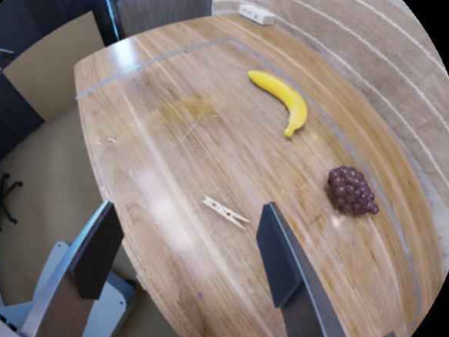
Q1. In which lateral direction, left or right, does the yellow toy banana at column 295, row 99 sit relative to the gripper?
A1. right

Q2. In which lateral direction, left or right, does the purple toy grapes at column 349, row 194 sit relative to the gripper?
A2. right

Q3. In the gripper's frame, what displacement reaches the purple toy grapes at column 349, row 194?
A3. right by 23.0 cm, down by 5.0 cm and forward by 9.4 cm

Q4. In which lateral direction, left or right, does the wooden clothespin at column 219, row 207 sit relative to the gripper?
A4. right

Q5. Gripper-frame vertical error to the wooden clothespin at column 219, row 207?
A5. down by 8.0 cm

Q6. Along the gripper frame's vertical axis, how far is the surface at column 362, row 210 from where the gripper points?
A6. down by 7.8 cm

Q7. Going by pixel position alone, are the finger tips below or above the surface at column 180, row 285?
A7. above

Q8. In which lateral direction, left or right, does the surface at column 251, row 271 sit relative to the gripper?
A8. right

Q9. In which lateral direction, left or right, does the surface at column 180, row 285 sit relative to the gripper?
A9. left

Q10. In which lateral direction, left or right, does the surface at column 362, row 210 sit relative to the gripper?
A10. right

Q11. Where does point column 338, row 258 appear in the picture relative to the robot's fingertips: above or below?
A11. below

